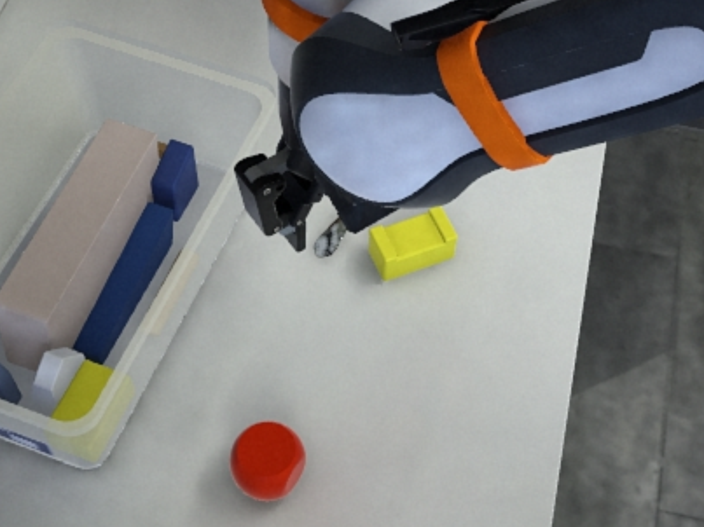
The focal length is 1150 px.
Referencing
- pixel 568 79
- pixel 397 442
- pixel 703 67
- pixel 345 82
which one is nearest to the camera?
pixel 703 67

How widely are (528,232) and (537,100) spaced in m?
0.54

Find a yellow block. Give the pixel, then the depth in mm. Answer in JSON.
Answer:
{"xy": [399, 250], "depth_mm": 940}

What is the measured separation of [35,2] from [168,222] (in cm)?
32.1

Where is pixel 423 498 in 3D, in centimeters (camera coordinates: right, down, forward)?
(5.3, 17.4, 85.7)

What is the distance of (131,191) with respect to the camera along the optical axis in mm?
919

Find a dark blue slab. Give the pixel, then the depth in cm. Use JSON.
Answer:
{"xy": [116, 316], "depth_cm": 90.9}

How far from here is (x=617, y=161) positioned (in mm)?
2176

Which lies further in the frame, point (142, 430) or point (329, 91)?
point (142, 430)

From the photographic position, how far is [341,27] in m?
0.51

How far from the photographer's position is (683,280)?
203.6cm

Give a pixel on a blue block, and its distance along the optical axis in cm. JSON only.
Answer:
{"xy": [168, 177], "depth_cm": 94.6}

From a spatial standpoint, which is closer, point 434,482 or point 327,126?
point 327,126

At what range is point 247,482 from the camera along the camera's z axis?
82.6cm

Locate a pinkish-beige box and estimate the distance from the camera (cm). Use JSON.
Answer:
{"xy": [75, 276], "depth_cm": 86.9}

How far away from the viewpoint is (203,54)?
1087mm

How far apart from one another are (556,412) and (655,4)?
1.776 ft

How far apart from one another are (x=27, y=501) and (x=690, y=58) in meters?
0.62

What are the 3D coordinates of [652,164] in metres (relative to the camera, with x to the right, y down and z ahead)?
(0.572, -0.188, 2.172)

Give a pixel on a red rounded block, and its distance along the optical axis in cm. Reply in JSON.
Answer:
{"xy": [282, 461], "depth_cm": 82.6}

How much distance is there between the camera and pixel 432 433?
0.89 metres

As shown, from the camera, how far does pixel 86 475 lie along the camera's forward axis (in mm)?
864
